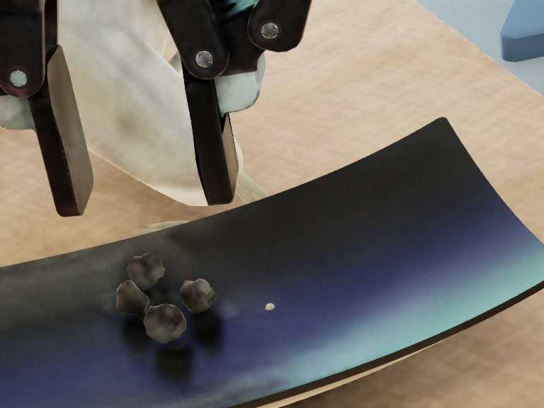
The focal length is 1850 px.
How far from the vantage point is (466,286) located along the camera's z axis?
20.54 inches

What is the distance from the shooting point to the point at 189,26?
468 millimetres

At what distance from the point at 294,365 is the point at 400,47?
25.6cm

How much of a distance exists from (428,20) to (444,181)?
8.10 inches

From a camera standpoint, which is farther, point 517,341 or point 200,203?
point 200,203

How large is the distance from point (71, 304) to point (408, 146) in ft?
0.383

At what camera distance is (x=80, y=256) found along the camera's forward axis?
0.575m

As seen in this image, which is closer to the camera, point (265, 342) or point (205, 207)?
point (265, 342)

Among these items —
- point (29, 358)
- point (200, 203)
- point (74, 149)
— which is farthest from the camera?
point (200, 203)

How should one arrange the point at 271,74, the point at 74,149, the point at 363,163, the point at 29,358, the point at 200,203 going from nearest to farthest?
the point at 74,149, the point at 29,358, the point at 363,163, the point at 200,203, the point at 271,74

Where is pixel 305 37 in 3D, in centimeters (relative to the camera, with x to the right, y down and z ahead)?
(1.4, -6.8, 76.1)

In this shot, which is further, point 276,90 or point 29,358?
point 276,90

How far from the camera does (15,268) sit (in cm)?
57.2

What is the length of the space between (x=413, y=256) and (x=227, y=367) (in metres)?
0.068

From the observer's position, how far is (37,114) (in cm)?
48.9

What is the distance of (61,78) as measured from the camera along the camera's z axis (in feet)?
1.634

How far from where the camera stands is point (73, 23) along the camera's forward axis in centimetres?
63.6

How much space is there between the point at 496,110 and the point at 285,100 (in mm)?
82

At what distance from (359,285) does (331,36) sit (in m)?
0.235

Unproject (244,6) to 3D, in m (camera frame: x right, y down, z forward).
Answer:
(-0.007, -0.050, 0.473)

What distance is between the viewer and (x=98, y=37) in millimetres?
634

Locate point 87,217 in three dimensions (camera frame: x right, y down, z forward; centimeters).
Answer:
(-6.4, 0.5, 64.7)

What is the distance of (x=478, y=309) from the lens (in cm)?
50.5
